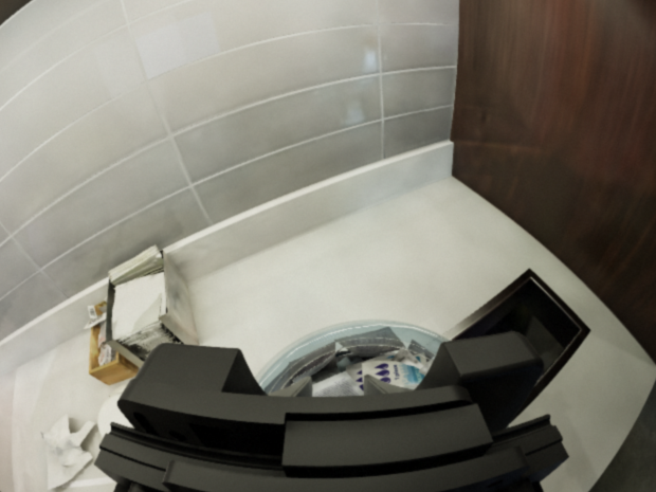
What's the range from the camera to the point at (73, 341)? Roughly 489 mm.
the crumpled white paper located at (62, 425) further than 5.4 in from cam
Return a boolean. True
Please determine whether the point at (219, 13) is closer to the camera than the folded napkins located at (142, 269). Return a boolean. True
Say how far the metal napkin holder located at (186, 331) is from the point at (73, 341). Roughly 408 mm.
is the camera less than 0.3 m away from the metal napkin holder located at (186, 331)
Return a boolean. False
